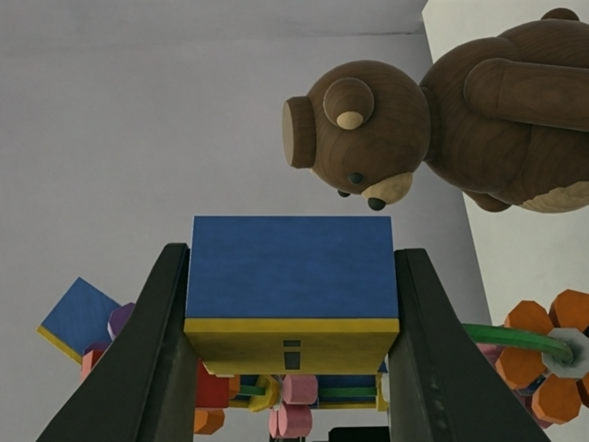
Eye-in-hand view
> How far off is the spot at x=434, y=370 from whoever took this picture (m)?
around 0.113 m
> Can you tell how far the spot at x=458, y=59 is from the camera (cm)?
around 31.8 cm
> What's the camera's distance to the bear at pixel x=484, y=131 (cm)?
around 30.5 cm
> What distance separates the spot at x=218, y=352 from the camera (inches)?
around 5.4 in
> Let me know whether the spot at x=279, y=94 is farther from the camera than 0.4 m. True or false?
true
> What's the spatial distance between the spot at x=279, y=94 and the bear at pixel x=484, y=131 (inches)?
around 18.2 in
